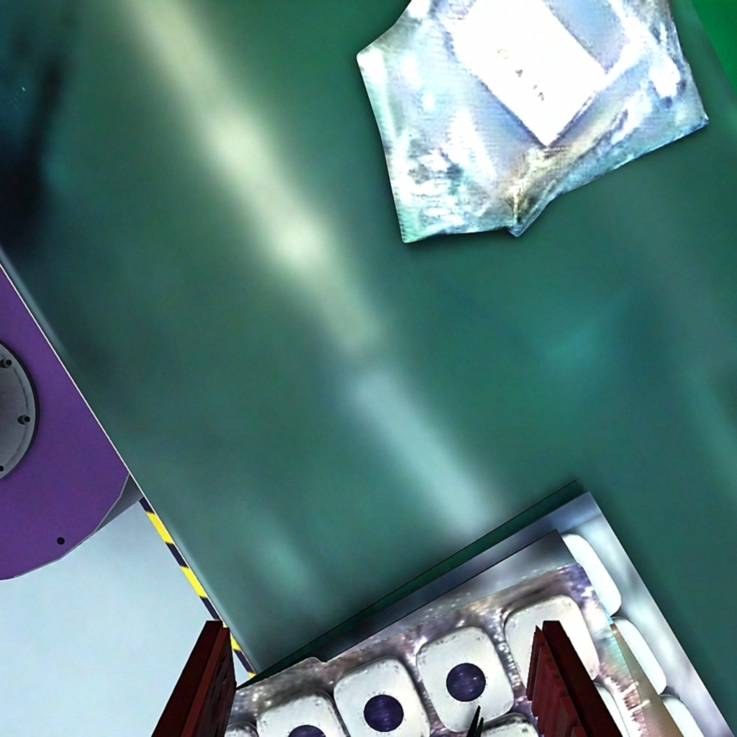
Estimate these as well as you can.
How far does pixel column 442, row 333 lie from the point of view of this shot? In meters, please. About 0.233 m.
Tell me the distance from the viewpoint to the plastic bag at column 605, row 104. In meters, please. About 0.216 m.
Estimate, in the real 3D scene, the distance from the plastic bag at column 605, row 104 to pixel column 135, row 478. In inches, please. About 11.6 in.
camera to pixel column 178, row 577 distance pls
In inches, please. About 41.6 in.
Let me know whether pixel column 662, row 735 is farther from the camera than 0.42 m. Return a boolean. False
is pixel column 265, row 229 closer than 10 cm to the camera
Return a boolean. False
